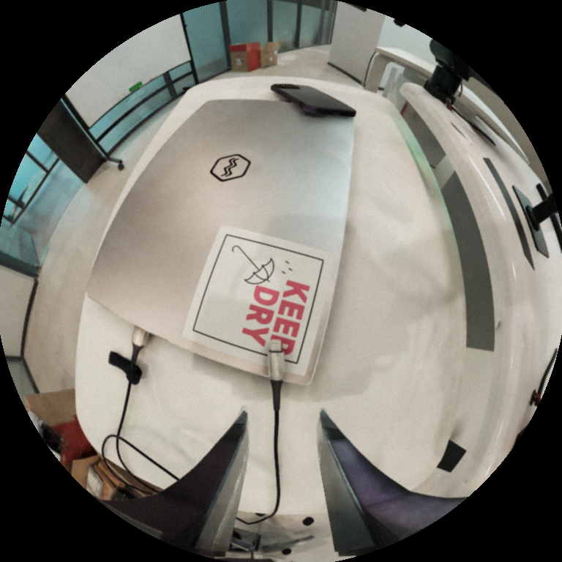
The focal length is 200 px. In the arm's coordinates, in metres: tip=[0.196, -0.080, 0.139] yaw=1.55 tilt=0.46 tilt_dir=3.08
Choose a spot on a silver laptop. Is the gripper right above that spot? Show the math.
Silver laptop: at (214, 280)
Going straight down, the gripper lands at: (280, 388)
Gap right in the picture: about -0.048 m
Gap up in the picture: about 0.081 m
Picture right, in the arm's axes = (cos(yaw), sin(yaw)) = (cos(1.55), sin(1.55)) = (0.021, 1.000)
Picture up, in the arm's axes = (-sin(yaw), cos(yaw)) = (-1.000, 0.021)
Move = gap right * picture right + gap up * picture up = -0.048 * (0.021, 1.000) + 0.081 * (-1.000, 0.021) = (-0.082, -0.046) m
Target = tip + move = (0.196, -0.080) + (-0.082, -0.046) = (0.114, -0.126) m
Length of the move = sqrt((-0.082)^2 + (-0.046)^2) = 0.094 m
Lined up (within 0.02 m)? 0.094 >= 0.02, so no
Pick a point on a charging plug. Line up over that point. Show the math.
Charging plug: at (276, 352)
Going straight down, the gripper lands at: (280, 388)
Gap right in the picture: about -0.003 m
Gap up in the picture: about 0.034 m
Picture right, in the arm's axes = (cos(yaw), sin(yaw)) = (cos(1.55), sin(1.55)) = (0.021, 1.000)
Picture up, in the arm's axes = (-sin(yaw), cos(yaw)) = (-1.000, 0.021)
Move = gap right * picture right + gap up * picture up = -0.003 * (0.021, 1.000) + 0.034 * (-1.000, 0.021) = (-0.034, -0.002) m
Target = tip + move = (0.196, -0.080) + (-0.034, -0.002) = (0.162, -0.082) m
Length of the move = sqrt((-0.034)^2 + (-0.002)^2) = 0.034 m
Lined up already (within 0.02 m)? 0.034 >= 0.02, so no
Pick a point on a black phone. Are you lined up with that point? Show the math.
Black phone: at (301, 92)
Going straight down, the gripper lands at: (280, 388)
Gap right in the picture: about 0.032 m
Gap up in the picture: about 0.383 m
Picture right, in the arm's axes = (cos(yaw), sin(yaw)) = (cos(1.55), sin(1.55)) = (0.021, 1.000)
Picture up, in the arm's axes = (-sin(yaw), cos(yaw)) = (-1.000, 0.021)
Move = gap right * picture right + gap up * picture up = 0.032 * (0.021, 1.000) + 0.383 * (-1.000, 0.021) = (-0.382, 0.040) m
Target = tip + move = (0.196, -0.080) + (-0.382, 0.040) = (-0.186, -0.040) m
Length of the move = sqrt((-0.382)^2 + 0.040^2) = 0.384 m
Lined up (within 0.02 m)? 0.384 >= 0.02, so no
